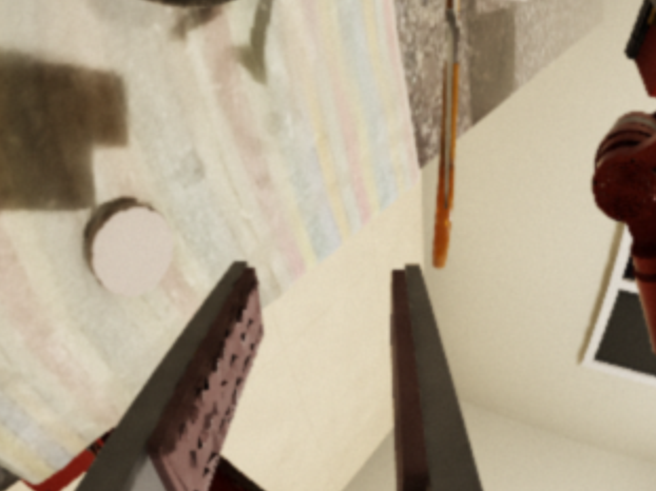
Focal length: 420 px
(1) What's the distance from my viewpoint to the orange handled scissors at (446,215)?
Solution: 12.0 cm
(2) Which of the spot at pixel (100,133) and the spot at pixel (165,199) is the camera farther from?
Solution: the spot at pixel (165,199)
(3) Tell me which of the spot at pixel (477,131) and the pale round disc at (127,253) sits nearer to the lens.
Solution: the pale round disc at (127,253)
(4) What's the distance to the spot at pixel (612,232) from the camera position?
Solution: 150.7 cm
(5) Who's closer to the camera, the spot at pixel (169,308) or the spot at pixel (304,361)?
Solution: the spot at pixel (169,308)
(6) What's the camera's distance to the spot at pixel (264,175)?
Solution: 17.0 cm
